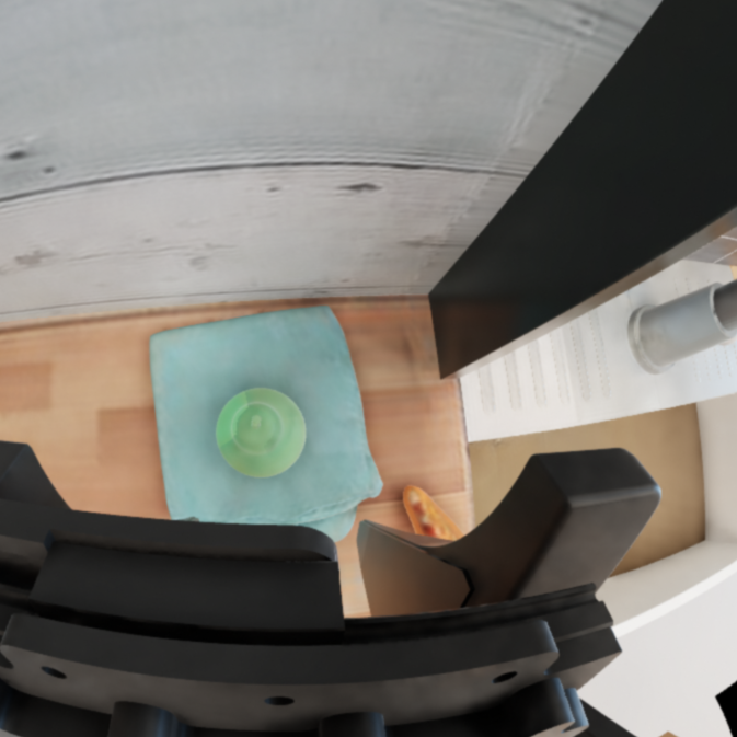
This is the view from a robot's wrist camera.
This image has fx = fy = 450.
Q: Using depth, how far is the spot at pixel (12, 446) from the green pear at pixel (246, 430)?
A: 122mm
Q: Estimate the true distance between the spot at pixel (519, 518) and the spot at pixel (695, 366).
A: 333mm
Q: Straight-line distance, the spot at pixel (517, 279) to the spot at pixel (547, 75)?
A: 78mm
Q: What's the depth to the green pear at pixel (246, 430)?
A: 165mm
Q: Check whether the distance from the camera to the spot at pixel (517, 279) is below 76mm. Write 1 for yes and 0 for no.
A: 0
Q: Compute the norm of the vector from the spot at pixel (592, 354) to the spot at pixel (651, 196).
A: 200mm
Q: the depth at the spot at pixel (519, 518)?
A: 60mm
